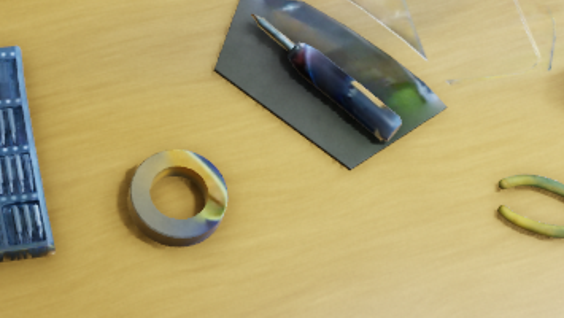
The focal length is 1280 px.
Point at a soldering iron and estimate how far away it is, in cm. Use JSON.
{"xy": [347, 97], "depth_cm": 87.3}
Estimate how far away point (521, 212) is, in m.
0.873
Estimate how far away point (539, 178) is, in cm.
87.8
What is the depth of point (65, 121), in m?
0.855
